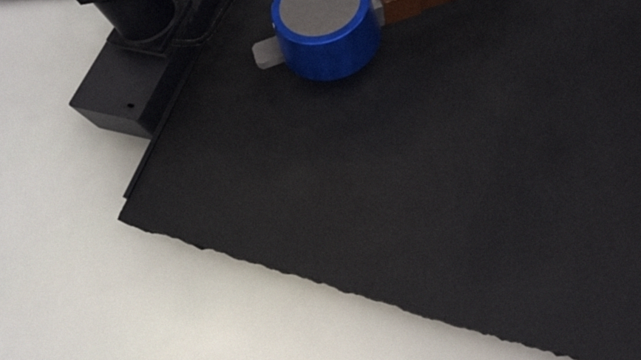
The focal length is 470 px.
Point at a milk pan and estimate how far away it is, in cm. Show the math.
Pixel: (344, 22)
Endpoints: (272, 4), (376, 50)
Span in pixels = √((376 − 272)² + (50 − 4)²) = 114 px
True span ≈ 10.4 cm
Depth = focal length × true span / span in pixels = 470 × 10.4 / 114 = 42.9 cm
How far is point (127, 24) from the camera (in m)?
0.444
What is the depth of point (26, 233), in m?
0.467
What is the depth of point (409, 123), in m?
0.430
